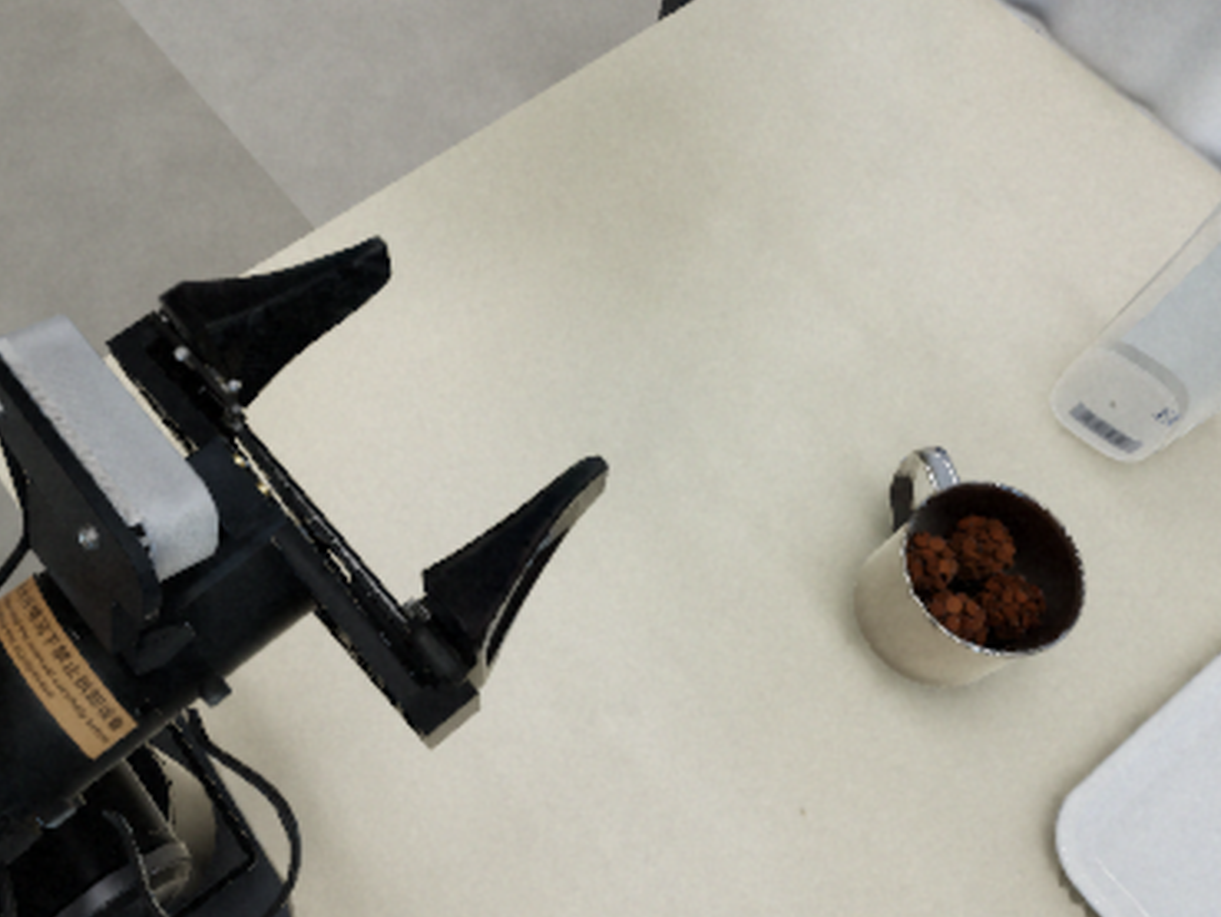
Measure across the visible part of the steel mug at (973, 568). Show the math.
True size: about 10.7 cm
Opposite edges: (914, 681), (1016, 490)
Size in pixels = sqrt((1016 - 914)^2 + (681 - 490)^2) = 217 px
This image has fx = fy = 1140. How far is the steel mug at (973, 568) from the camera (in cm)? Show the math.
Depth = focal length * true size / size in pixels = 1140 * 10.7 / 217 = 56.2 cm
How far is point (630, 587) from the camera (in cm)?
59.5
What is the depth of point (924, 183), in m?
0.705
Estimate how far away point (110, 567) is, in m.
0.260
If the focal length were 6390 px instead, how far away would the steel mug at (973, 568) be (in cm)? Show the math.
Depth = focal length * true size / size in pixels = 6390 * 10.7 / 217 = 315.1 cm
